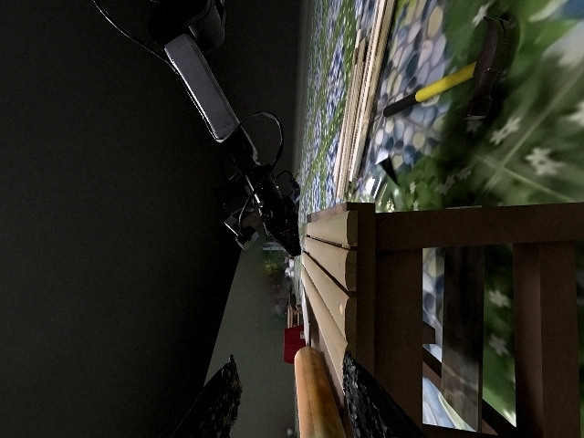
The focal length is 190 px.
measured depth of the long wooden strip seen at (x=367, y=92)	67 centimetres.
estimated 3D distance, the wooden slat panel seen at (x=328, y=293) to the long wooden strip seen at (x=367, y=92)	77 centimetres.
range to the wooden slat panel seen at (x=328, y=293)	15 centimetres.
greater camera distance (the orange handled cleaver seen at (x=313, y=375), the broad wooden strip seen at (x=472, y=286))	The broad wooden strip.
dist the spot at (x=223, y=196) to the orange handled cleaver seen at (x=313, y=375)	35 centimetres.
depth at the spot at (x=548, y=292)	16 centimetres.
